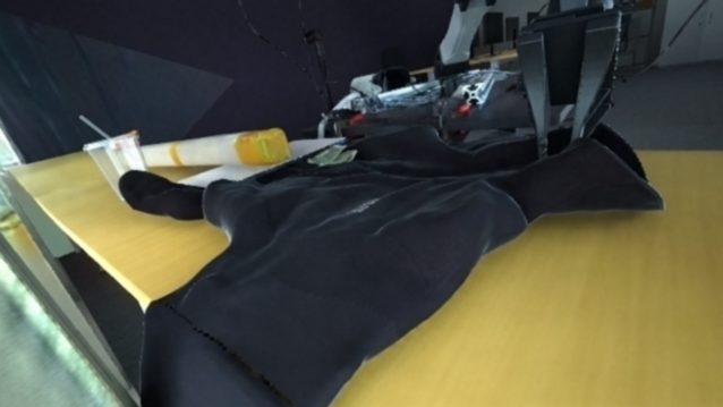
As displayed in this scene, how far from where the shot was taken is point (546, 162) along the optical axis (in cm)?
23.4

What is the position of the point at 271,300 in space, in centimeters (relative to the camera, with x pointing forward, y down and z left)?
(22.3, 6.9, 6.3)

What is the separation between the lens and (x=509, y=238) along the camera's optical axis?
22.7 centimetres

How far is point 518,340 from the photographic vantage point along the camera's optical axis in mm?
171

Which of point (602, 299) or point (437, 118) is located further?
point (437, 118)

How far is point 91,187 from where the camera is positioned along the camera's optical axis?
0.852m

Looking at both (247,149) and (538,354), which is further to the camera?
(247,149)

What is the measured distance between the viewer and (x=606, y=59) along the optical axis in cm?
26.0

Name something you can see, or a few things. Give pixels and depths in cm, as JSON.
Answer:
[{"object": "clear plastic cup", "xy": [108, 143], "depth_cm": 58.6}, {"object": "black garment", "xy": [314, 286], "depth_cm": 22.0}, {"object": "banknote", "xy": [330, 154], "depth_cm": 58.4}, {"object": "long roll", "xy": [166, 154], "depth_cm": 80.9}]

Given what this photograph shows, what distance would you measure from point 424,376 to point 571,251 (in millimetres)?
150

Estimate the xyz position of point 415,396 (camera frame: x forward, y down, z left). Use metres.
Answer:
(0.153, 0.093, -0.026)

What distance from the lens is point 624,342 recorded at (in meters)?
0.158

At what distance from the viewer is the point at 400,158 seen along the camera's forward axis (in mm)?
505

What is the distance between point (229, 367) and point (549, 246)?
0.776 ft

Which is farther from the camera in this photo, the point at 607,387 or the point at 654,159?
the point at 654,159

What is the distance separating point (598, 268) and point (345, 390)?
181mm

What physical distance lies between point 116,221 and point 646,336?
65.1 centimetres

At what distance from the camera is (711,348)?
14.8cm
